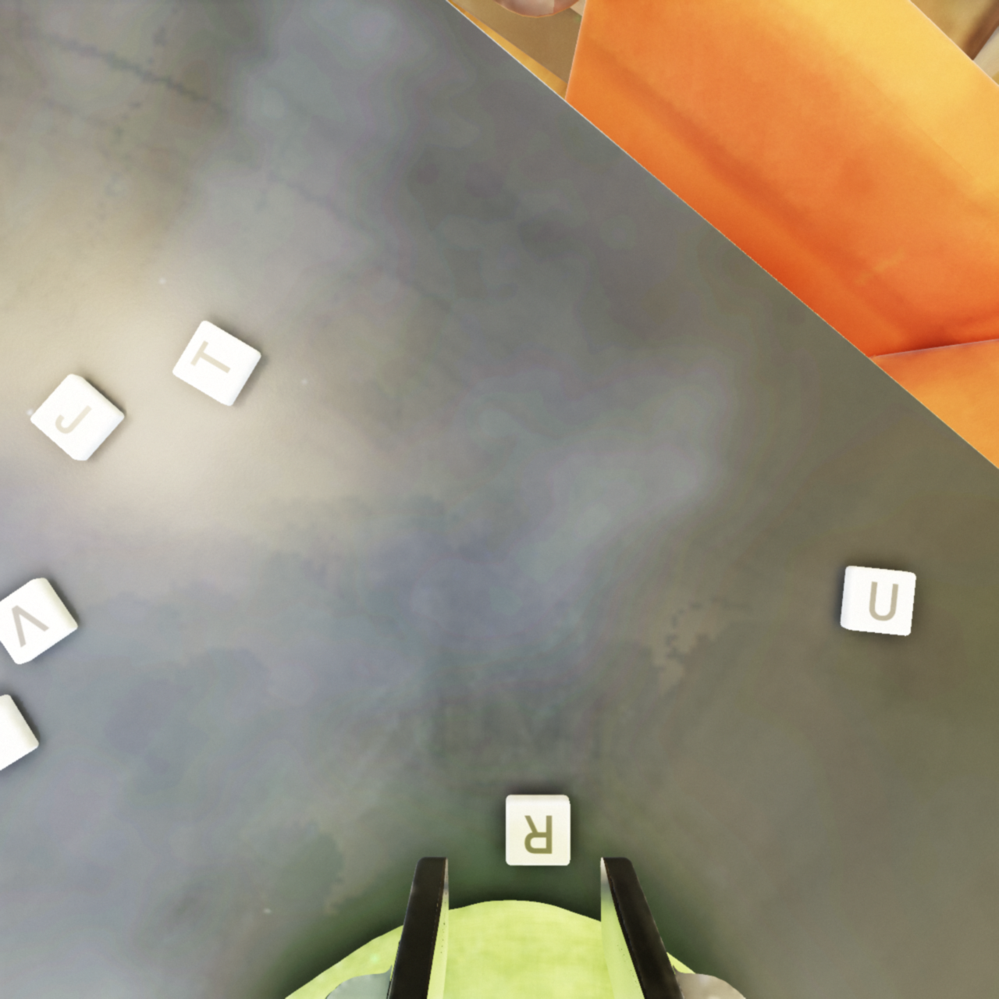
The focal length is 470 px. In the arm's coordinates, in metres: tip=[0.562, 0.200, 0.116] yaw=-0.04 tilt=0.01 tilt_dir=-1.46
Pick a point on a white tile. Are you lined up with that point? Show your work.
White tile: at (532, 824)
Going straight down, the gripper lands at: (520, 825)
Error right in the picture ≈ 0.004 m
Error up in the picture ≈ 0.000 m
Picture right, in the arm's axes = (cos(yaw), sin(yaw)) = (cos(-0.04), sin(-0.04)) = (0.999, -0.040)
Picture up, in the arm's axes = (-sin(yaw), cos(yaw)) = (0.040, 0.999)
Move = error right · picture right + error up · picture up = 0.004 · (0.999, -0.040) + 0.000 · (0.040, 0.999) = (0.004, 0.000) m
New position = tip + move = (0.562, 0.200) + (0.004, 0.000) = (0.566, 0.200) m
Distance to move = √(0.004² + 0.000²) = 0.004 m
Lined up (within 0.02 m)? 0.004 < 0.02, so yes
